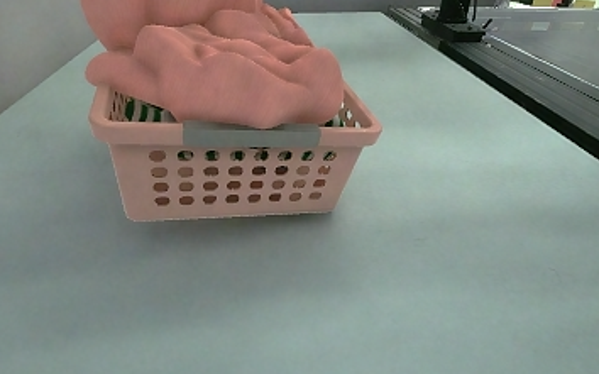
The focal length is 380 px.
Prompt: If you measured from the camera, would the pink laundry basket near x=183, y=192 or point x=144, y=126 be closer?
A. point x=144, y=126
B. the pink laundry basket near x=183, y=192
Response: A.

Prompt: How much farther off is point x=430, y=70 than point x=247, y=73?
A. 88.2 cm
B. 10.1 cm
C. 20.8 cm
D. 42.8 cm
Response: D.

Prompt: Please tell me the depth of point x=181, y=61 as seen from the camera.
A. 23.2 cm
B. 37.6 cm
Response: A.

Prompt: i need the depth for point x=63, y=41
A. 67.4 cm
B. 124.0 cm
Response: A.

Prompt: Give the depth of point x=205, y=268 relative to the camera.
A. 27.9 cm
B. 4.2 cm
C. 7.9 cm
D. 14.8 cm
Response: A.

